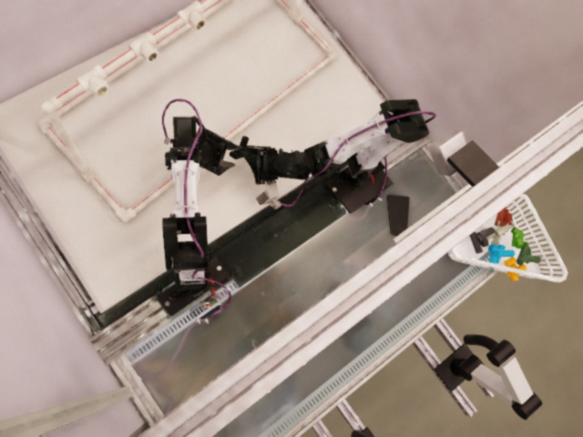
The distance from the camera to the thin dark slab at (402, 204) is 1.63 meters.
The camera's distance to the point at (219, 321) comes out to 1.46 meters.
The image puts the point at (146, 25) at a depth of 1.68 meters.
